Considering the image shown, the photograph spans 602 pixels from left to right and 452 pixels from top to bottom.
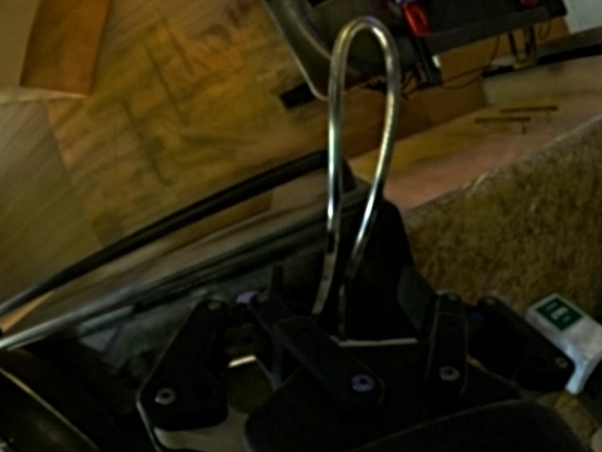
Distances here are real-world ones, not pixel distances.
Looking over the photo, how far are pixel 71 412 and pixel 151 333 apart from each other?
14.9 cm

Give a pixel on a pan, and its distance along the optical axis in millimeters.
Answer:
(25, 413), 314 millimeters

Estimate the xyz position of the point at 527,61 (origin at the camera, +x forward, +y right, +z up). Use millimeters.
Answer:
(375, 404, 284)

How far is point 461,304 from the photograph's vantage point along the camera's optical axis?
11.5cm

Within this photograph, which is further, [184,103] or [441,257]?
[184,103]

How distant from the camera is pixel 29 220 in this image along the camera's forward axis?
3.736 ft

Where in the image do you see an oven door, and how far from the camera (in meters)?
[290, 197], 0.417 meters

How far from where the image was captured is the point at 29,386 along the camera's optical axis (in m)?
0.21

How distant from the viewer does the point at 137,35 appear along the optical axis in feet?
3.14

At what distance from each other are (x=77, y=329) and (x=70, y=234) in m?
1.22

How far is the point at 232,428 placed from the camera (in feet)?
0.21

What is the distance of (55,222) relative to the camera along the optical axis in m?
1.15

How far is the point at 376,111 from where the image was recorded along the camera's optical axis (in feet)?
3.62

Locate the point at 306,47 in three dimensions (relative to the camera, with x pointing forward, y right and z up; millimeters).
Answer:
(362, 9, 239)

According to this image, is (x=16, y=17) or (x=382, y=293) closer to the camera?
(x=382, y=293)

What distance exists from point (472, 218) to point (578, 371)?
246 millimetres

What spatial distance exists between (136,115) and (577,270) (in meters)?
1.42

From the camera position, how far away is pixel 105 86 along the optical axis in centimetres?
100.6

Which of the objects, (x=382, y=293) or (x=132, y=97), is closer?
(x=382, y=293)
